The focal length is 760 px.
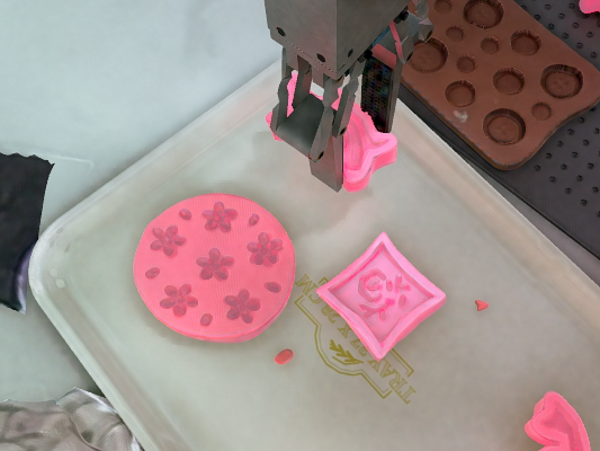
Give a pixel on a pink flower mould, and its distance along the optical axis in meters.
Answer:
[242,279], 0.495 meters

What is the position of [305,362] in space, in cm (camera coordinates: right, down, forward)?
(0.4, 8.7, 48.6)

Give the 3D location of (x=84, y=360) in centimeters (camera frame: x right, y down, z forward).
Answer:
(-13.5, 8.4, 48.0)

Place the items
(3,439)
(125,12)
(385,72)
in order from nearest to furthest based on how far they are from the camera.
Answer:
(385,72) → (3,439) → (125,12)

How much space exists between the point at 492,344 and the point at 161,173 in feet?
0.829

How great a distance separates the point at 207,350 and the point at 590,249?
0.260 metres

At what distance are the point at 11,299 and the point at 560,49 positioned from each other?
427 mm

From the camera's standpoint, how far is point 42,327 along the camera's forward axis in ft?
1.663

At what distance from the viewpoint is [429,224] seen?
20.43 inches

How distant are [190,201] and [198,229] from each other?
22mm

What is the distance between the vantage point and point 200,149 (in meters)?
0.547

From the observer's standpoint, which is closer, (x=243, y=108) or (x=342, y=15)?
(x=342, y=15)

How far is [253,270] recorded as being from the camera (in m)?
0.496

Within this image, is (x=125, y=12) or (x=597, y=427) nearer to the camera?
(x=597, y=427)

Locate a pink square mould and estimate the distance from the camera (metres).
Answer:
(391,301), 0.487 metres

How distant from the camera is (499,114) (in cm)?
54.9

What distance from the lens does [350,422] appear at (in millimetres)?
470

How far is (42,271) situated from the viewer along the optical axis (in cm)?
50.7

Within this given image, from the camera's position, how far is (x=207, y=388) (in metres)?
0.482
